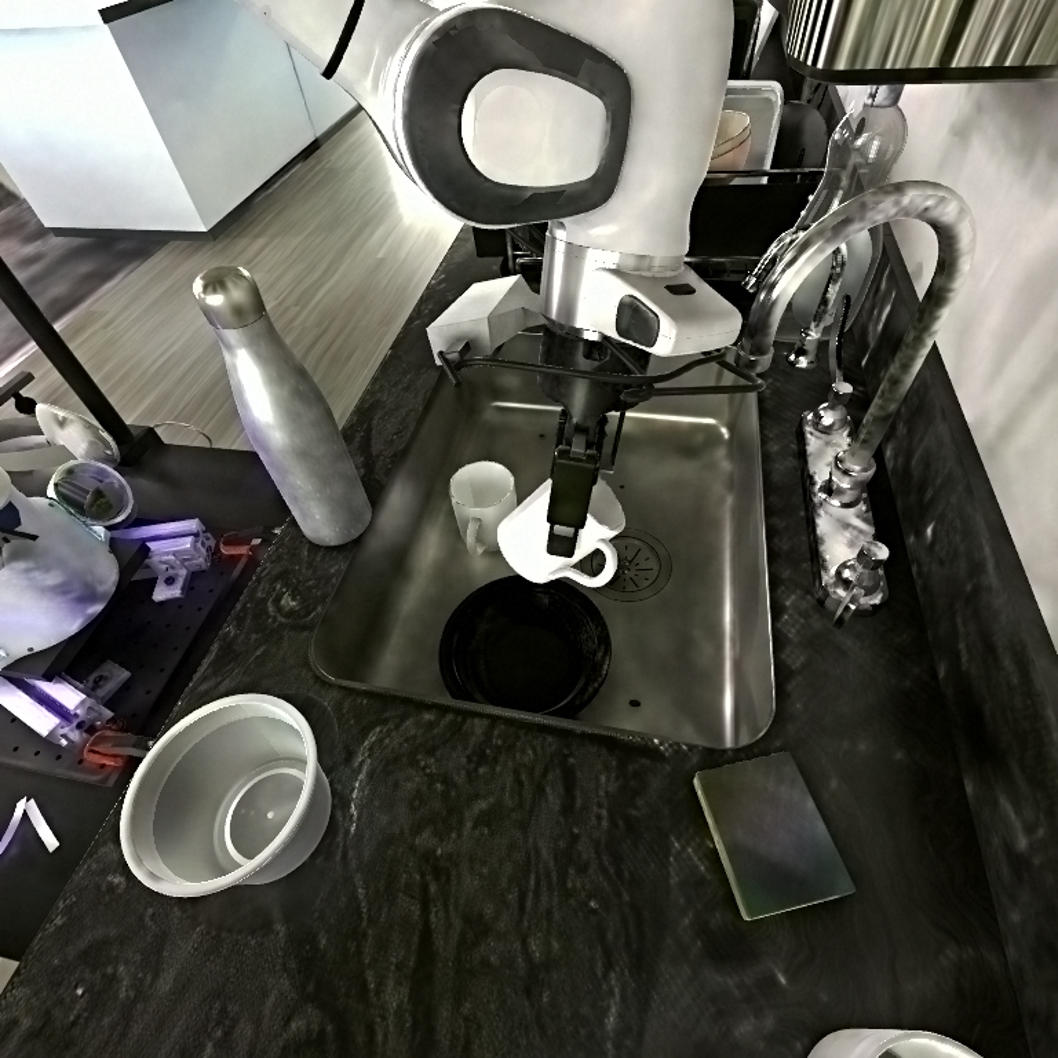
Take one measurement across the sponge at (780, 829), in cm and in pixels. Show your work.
True size ≈ 7.1 cm
Edges: (719, 852), (820, 815)
Size in pixels = √((820 − 719)² + (852 − 815)²) = 108 px
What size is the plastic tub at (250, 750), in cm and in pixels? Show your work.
True size ≈ 11.3 cm
Edges: (192, 712), (247, 884)
Size in pixels = √((247 − 192)² + (884 − 712)²) = 181 px
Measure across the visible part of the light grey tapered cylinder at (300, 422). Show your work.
True size ≈ 6.9 cm
Edges: (253, 446), (330, 408)
Size in pixels = √((330 − 253)² + (446 − 408)²) = 86 px
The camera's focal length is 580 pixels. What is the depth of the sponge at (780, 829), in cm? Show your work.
Distance = focal length × true size / size in pixels = 580 × 7.1 / 108 = 38.1 cm
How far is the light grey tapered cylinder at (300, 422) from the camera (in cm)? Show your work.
Distance = focal length × true size / size in pixels = 580 × 6.9 / 86 = 46.5 cm
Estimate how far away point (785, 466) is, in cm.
60.2
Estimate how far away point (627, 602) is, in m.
0.678
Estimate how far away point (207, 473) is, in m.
0.839
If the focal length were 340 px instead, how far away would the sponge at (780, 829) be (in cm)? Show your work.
Distance = focal length × true size / size in pixels = 340 × 7.1 / 108 = 22.4 cm
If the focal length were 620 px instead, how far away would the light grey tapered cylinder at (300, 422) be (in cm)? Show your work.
Distance = focal length × true size / size in pixels = 620 × 6.9 / 86 = 49.7 cm
